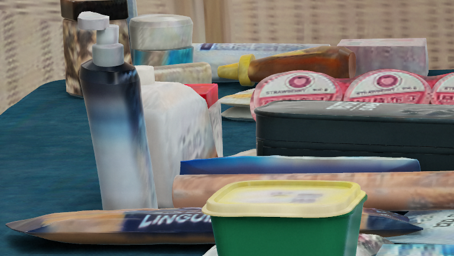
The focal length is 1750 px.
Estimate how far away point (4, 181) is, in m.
1.435
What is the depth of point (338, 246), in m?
1.031
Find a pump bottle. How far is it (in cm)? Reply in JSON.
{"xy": [122, 125], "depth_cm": 122.9}
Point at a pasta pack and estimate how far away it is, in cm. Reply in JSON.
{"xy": [84, 232], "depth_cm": 116.6}
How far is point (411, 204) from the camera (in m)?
1.204
